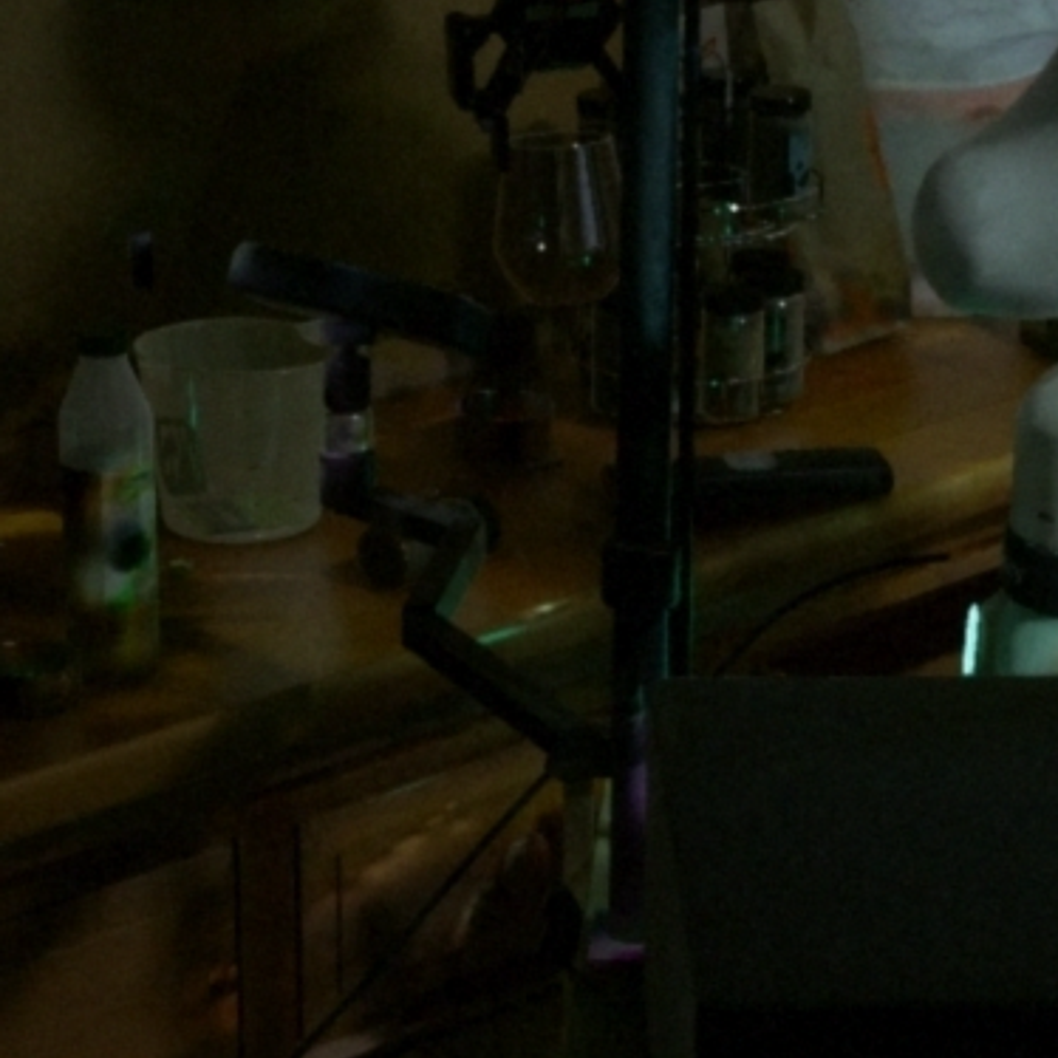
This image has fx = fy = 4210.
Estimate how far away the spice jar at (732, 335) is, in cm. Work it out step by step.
True span ≈ 7.1 cm
Endpoints: (732, 280), (732, 379)
Apparent span = 379 - 280 = 99 px
Depth = focal length · true span / apparent span = 4210 · 7.1 / 99 = 301.9 cm
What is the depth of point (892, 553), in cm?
293.0
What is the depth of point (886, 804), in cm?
213.5
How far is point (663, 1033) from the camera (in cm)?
216.4
